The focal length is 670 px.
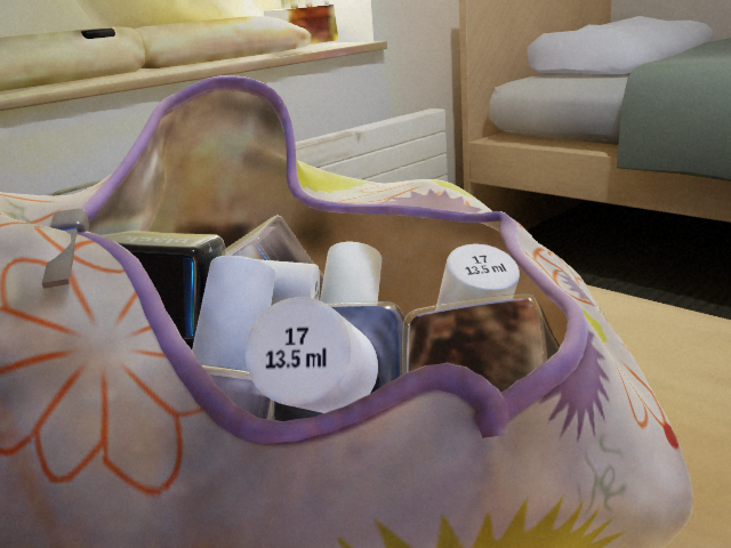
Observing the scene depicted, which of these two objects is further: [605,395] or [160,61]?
[160,61]

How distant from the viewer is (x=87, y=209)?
0.158 meters

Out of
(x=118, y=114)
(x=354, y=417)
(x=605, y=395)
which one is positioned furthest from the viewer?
(x=118, y=114)

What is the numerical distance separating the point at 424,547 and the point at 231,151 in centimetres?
18.2

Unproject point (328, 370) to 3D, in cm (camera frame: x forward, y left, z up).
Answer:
(10.0, 0.6, -1.4)

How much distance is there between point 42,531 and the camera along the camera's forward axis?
0.376ft

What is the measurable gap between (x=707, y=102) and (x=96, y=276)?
1.820 m

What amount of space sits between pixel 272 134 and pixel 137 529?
0.499 ft

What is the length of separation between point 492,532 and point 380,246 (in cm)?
18.3

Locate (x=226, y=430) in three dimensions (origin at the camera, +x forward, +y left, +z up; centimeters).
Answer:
(10.7, 2.2, -2.5)

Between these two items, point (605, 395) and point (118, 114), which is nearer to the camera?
point (605, 395)

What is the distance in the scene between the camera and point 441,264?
10.47 inches

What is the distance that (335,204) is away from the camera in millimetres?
201

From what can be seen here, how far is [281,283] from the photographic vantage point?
0.591 ft

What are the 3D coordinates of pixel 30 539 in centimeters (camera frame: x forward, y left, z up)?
(11.5, 5.7, -4.6)

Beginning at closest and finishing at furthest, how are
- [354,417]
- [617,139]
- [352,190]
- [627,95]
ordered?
[354,417] → [352,190] → [627,95] → [617,139]

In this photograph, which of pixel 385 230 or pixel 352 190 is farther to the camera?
pixel 385 230

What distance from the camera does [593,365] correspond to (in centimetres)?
11.6

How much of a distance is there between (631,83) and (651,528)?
1.868 metres

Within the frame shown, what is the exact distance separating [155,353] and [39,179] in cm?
146.8

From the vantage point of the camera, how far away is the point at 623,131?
5.994 feet

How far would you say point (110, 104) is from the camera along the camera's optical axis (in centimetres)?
149.0

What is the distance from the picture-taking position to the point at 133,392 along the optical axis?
11.9cm
